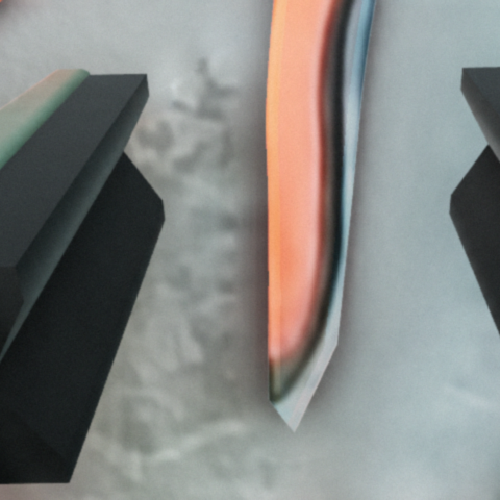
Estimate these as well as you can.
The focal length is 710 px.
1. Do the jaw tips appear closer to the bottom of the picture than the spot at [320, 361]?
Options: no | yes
no
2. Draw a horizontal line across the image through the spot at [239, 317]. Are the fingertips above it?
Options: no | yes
yes
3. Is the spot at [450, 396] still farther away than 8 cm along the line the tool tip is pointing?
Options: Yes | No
No
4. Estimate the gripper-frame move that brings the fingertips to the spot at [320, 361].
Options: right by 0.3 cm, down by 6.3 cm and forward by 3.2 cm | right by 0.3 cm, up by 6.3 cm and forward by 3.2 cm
right by 0.3 cm, down by 6.3 cm and forward by 3.2 cm
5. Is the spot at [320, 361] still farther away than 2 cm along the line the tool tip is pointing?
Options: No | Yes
Yes
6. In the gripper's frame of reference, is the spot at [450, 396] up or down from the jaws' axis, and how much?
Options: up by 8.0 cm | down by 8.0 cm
down by 8.0 cm
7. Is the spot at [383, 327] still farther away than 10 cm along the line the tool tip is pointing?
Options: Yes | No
No
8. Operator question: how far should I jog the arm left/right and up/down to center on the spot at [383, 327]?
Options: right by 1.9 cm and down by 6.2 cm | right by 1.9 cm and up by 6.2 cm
right by 1.9 cm and down by 6.2 cm
